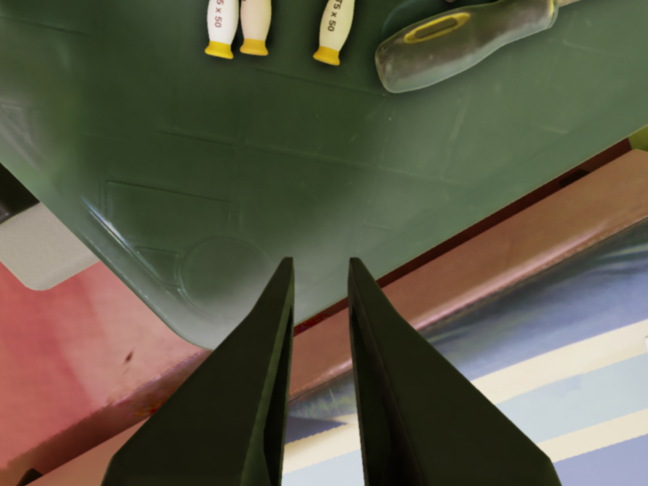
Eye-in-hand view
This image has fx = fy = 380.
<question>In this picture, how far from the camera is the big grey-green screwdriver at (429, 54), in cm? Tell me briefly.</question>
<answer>In camera coordinates, the big grey-green screwdriver at (429, 54) has a depth of 17.9 cm.</answer>
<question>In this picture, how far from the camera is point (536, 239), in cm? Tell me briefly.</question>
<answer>In camera coordinates, point (536, 239) has a depth of 76.1 cm.</answer>
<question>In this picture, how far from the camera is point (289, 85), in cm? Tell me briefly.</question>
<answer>In camera coordinates, point (289, 85) has a depth of 21.1 cm.</answer>
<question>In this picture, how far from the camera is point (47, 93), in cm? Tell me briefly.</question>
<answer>In camera coordinates, point (47, 93) has a depth of 20.6 cm.</answer>
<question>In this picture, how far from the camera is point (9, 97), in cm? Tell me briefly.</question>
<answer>In camera coordinates, point (9, 97) has a depth of 20.6 cm.</answer>
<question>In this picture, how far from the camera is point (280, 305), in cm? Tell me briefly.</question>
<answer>In camera coordinates, point (280, 305) has a depth of 9.3 cm.</answer>
